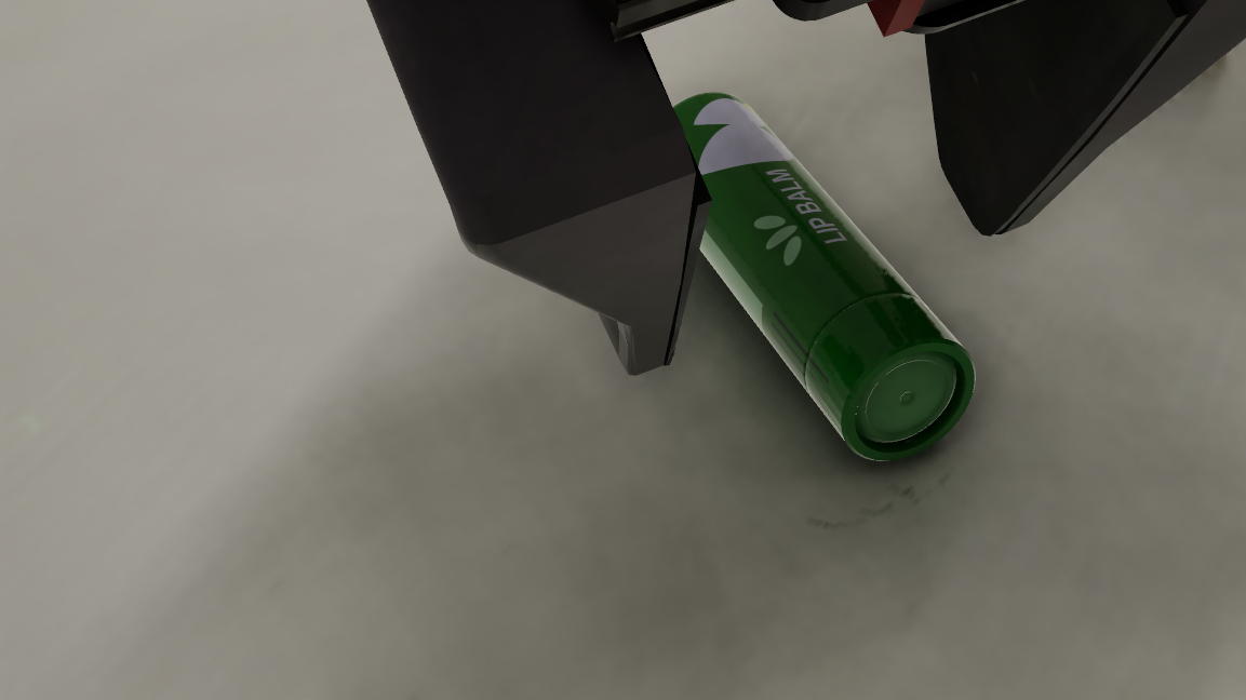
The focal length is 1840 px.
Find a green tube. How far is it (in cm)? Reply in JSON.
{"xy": [884, 366], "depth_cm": 22.7}
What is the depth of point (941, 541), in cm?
22.9
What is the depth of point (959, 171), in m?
0.244
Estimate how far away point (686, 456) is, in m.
0.246
